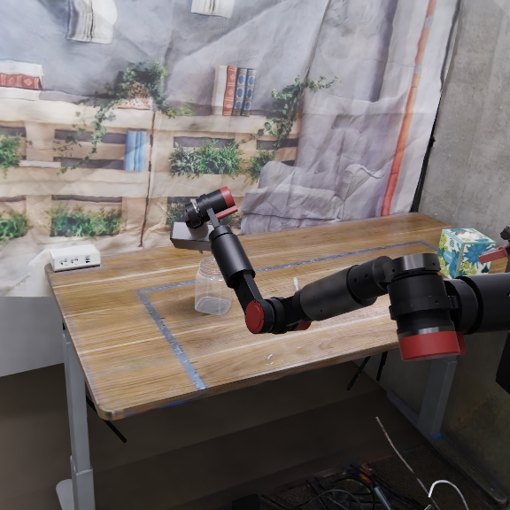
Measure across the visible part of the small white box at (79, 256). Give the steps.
Real size ≈ 14.4 cm
Edges: (50, 261), (99, 254)
Size in pixels = √((99 − 50)² + (261 − 254)²) = 49 px
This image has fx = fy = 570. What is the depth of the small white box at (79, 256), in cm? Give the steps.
Distance from the camera = focal length × real size ÷ size in pixels = 570 × 14.4 ÷ 49 = 167.5 cm
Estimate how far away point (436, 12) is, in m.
1.956
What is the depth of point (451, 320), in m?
0.760
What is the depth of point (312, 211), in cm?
208.3
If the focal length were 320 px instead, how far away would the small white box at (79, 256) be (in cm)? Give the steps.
Distance from the camera = focal length × real size ÷ size in pixels = 320 × 14.4 ÷ 49 = 94.0 cm
